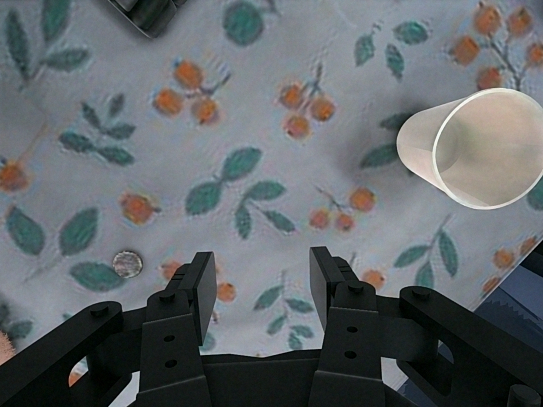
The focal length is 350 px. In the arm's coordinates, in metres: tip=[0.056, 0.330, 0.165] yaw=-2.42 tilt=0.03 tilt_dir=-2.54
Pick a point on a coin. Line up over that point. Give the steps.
Coin: pixel (128, 268)
Spot straight below the gripper: (256, 198)
Offset right in the picture ≈ -0.113 m
Offset up in the picture ≈ -0.055 m
Picture right, in the arm's axes = (cos(yaw), sin(yaw)) = (cos(-2.42), sin(-2.42)) = (-0.751, -0.661)
Picture up, in the arm's axes = (-sin(yaw), cos(yaw)) = (0.661, -0.751)
Move = offset right · picture right + offset up · picture up = -0.113 · (-0.751, -0.661) + (-0.055) · (0.661, -0.751) = (0.049, 0.116) m
New position = tip + move = (0.056, 0.330) + (0.049, 0.116) = (0.105, 0.446) m
Length of the move = √(0.049² + 0.116²) = 0.126 m
Already lined up (within 0.02 m)? 0.126 ≥ 0.02, so no
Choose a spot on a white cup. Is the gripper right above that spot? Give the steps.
White cup: pixel (486, 143)
Spot straight below the gripper: (256, 198)
Offset right in the picture ≈ 0.175 m
Offset up in the picture ≈ 0.041 m
Picture right, in the arm's axes = (cos(yaw), sin(yaw)) = (cos(-2.42), sin(-2.42)) = (-0.751, -0.661)
Picture up, in the arm's axes = (-sin(yaw), cos(yaw)) = (0.661, -0.751)
Move = offset right · picture right + offset up · picture up = 0.175 · (-0.751, -0.661) + 0.041 · (0.661, -0.751) = (-0.104, -0.146) m
New position = tip + move = (0.056, 0.330) + (-0.104, -0.146) = (-0.048, 0.184) m
Length of the move = √((-0.104)² + (-0.146)²) = 0.179 m
Lined up (within 0.02 m)? 0.179 ≥ 0.02, so no
